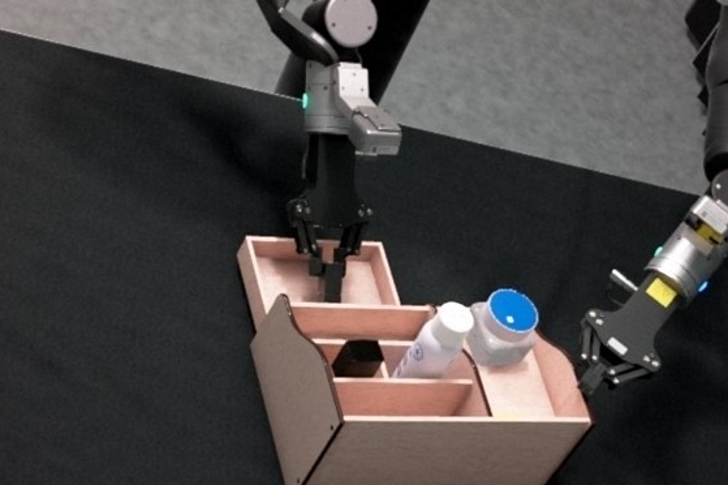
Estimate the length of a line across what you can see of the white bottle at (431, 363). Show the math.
True size ≈ 4.3 cm
Edges: (410, 349), (446, 373)
Size in pixels = √((446 - 410)² + (373 - 349)²) = 43 px
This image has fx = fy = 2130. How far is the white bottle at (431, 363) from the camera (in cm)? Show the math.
Depth = focal length × true size / size in pixels = 2130 × 4.3 / 43 = 213.0 cm
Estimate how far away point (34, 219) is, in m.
2.183
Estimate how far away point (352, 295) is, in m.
2.266
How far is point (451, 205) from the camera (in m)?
2.425
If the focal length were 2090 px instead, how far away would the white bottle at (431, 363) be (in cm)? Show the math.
Depth = focal length × true size / size in pixels = 2090 × 4.3 / 43 = 209.0 cm
